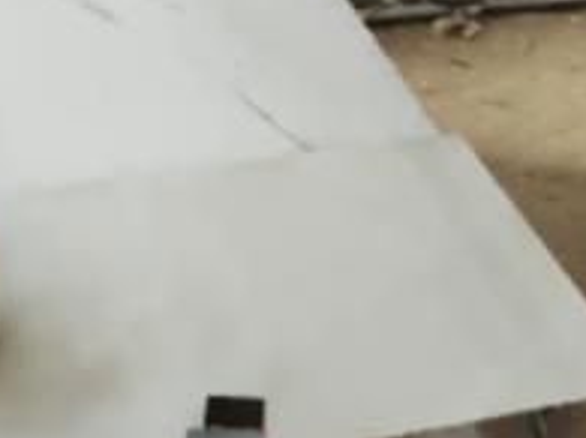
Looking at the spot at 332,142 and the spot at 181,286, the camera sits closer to the spot at 181,286.
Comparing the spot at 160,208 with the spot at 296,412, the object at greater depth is the spot at 160,208.
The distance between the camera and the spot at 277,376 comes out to 638 mm.
